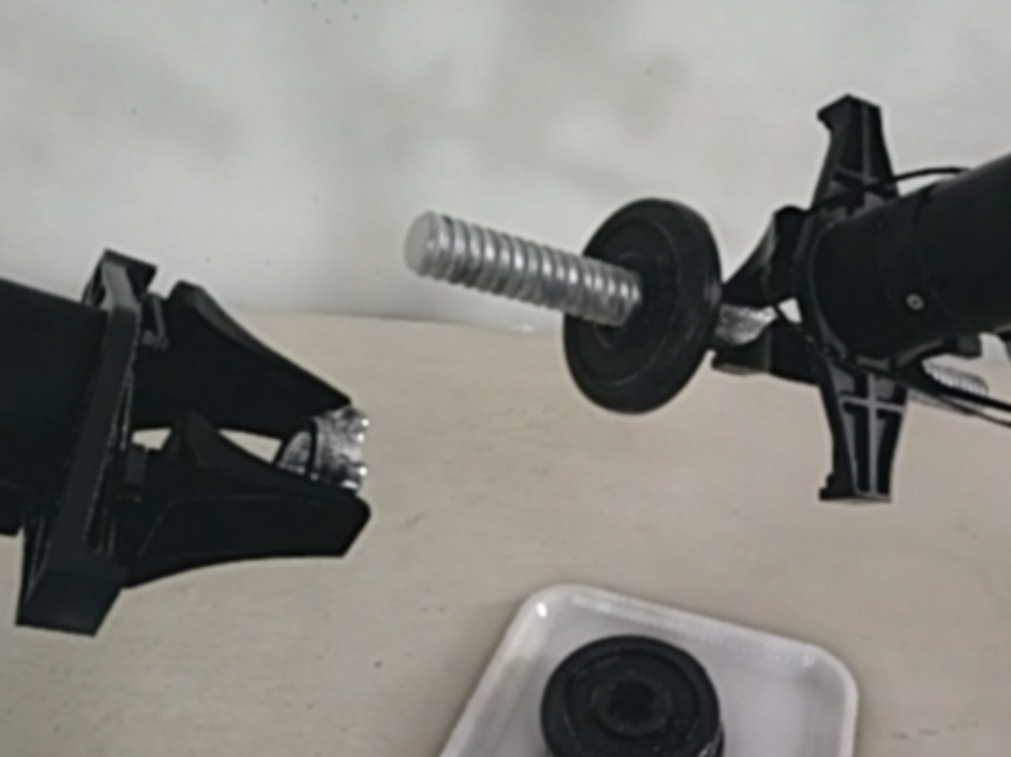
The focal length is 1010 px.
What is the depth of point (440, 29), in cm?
77.6
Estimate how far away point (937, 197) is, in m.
0.344
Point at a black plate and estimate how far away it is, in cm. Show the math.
Location: (674, 301)
Endpoints: (613, 413), (674, 201)
Apparent span = √((674 − 613)² + (413 − 201)²) = 221 px
True span ≈ 9.1 cm
Distance = focal length × true span / apparent span = 1010 × 9.1 / 221 = 41.6 cm
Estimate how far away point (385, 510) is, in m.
0.685
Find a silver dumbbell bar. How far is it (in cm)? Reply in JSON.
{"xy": [471, 263], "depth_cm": 37.0}
